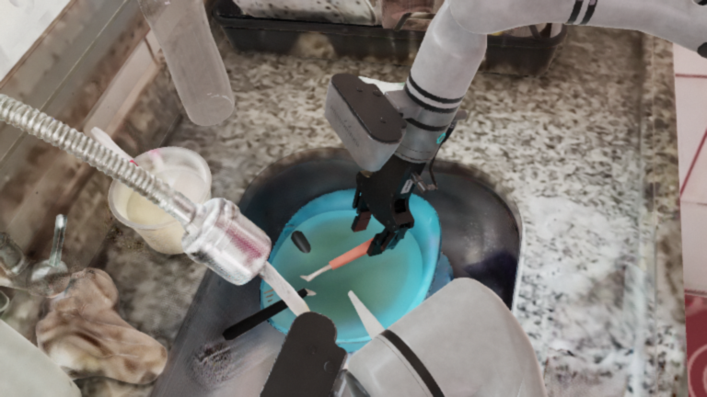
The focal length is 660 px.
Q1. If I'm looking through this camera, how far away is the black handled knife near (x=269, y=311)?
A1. 75.6 centimetres.

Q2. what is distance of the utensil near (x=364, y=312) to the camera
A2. 73.0 centimetres.

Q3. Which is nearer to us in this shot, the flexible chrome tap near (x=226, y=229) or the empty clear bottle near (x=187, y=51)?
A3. The flexible chrome tap.

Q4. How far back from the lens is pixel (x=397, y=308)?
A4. 74.3 centimetres.

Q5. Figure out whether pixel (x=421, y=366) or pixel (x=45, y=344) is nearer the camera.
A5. Pixel (x=421, y=366).

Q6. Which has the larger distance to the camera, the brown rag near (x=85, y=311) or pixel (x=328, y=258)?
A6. Pixel (x=328, y=258).

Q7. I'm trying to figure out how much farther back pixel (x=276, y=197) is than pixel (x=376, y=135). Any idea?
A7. 27.0 centimetres.

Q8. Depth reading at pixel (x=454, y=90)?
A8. 60.8 centimetres.

